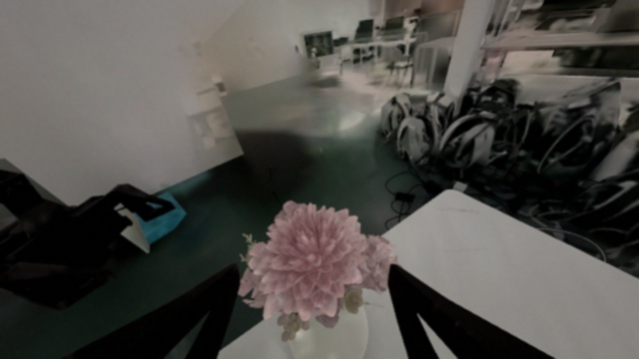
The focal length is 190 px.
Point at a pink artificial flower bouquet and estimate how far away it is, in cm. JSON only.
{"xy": [315, 274], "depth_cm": 10.9}
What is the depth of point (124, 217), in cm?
29.9
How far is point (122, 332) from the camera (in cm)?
5.0
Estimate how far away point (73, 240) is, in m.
0.246
